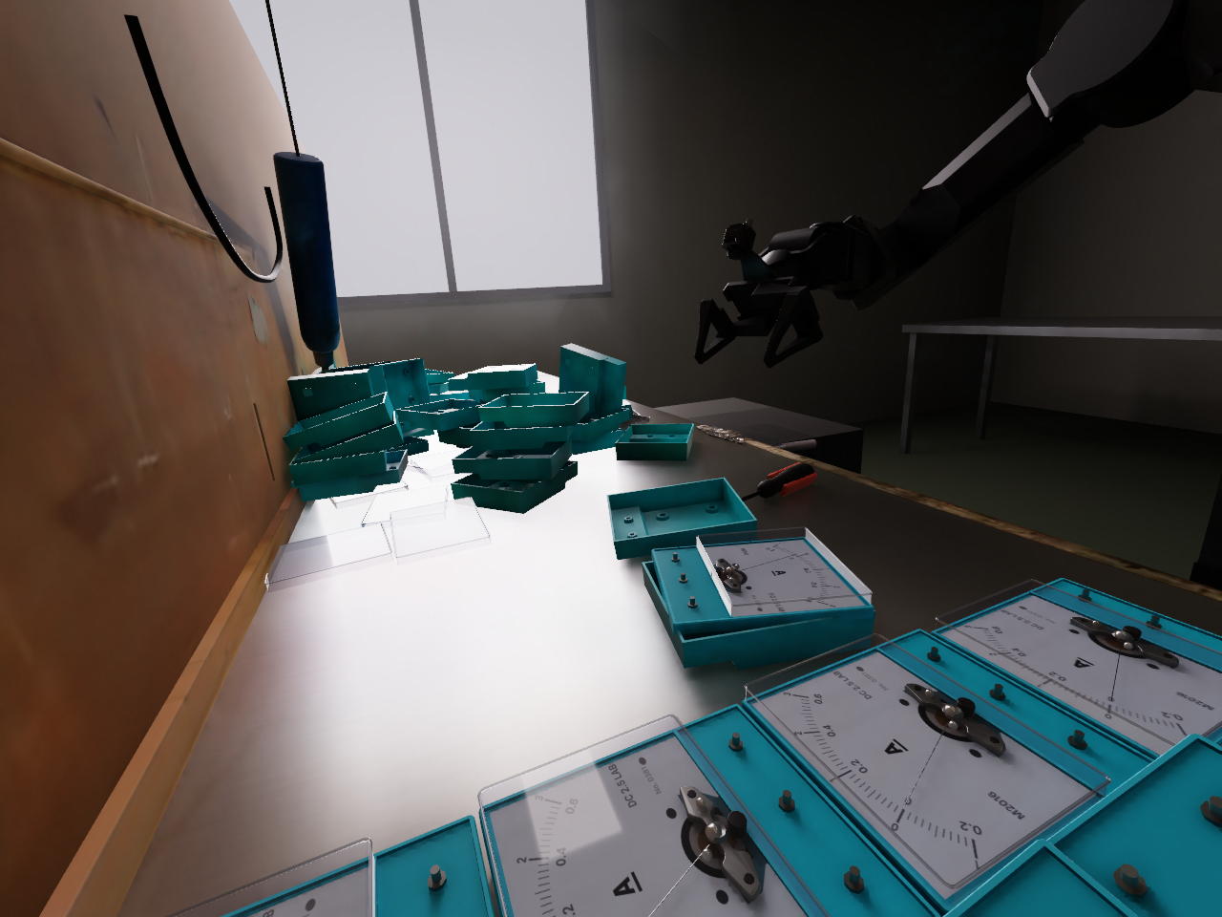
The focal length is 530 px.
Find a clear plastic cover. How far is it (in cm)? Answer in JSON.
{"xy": [467, 522], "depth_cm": 49.6}
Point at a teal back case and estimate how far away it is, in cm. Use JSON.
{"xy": [559, 403], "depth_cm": 69.0}
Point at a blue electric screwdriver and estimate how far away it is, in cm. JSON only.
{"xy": [306, 236], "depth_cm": 64.8}
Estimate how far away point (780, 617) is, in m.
0.29
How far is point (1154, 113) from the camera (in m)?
0.60
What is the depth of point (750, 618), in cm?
29.2
